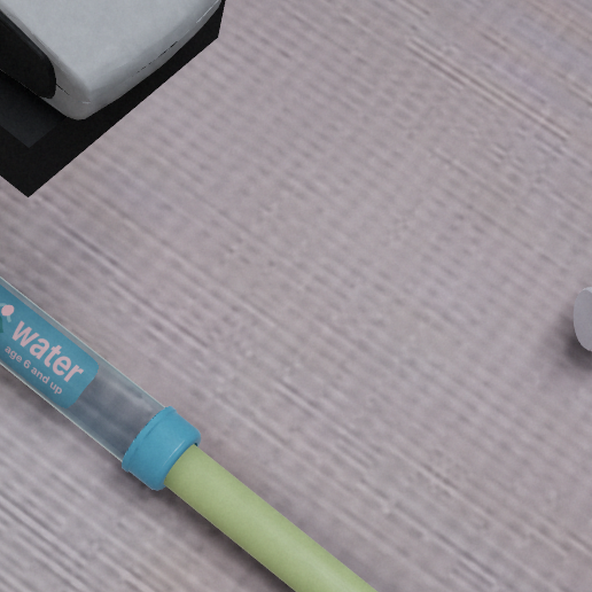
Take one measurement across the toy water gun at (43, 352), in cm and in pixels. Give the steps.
Real span ≈ 3.0 cm
Endpoints: (22, 382), (64, 326)
Apparent span = √((64 − 22)² + (382 − 326)²) = 70 px
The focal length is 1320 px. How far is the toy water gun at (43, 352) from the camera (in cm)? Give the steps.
Distance from the camera = focal length × real span / apparent span = 1320 × 3.0 / 70 = 56.6 cm
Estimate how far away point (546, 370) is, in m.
0.652
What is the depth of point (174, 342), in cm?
62.3
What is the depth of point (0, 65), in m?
0.377
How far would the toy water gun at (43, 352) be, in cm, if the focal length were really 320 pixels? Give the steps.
Distance from the camera = focal length × real span / apparent span = 320 × 3.0 / 70 = 13.7 cm
